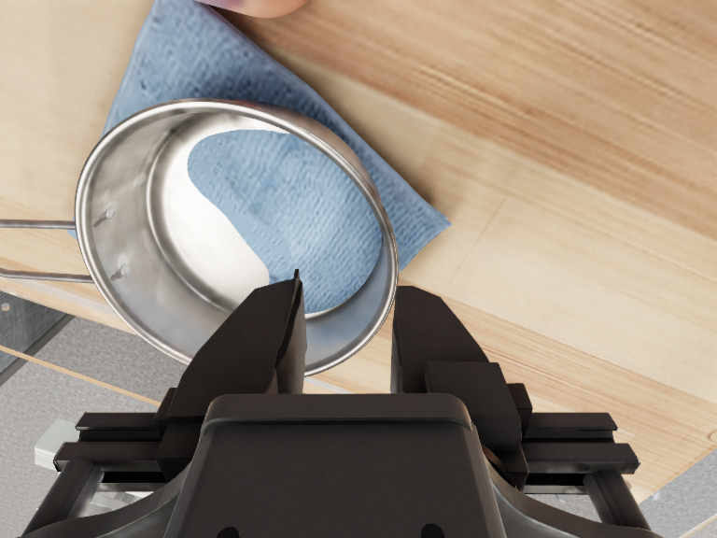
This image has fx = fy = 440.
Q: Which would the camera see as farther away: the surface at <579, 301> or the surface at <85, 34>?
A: surface at <579, 301>
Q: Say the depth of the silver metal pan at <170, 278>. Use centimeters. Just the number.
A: 16.5
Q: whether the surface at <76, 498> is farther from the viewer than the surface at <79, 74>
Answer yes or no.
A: No
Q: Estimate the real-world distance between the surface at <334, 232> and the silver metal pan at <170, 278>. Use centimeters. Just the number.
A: 6.6
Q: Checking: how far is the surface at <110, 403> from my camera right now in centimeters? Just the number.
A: 117.5
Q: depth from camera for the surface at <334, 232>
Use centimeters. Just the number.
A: 15.1
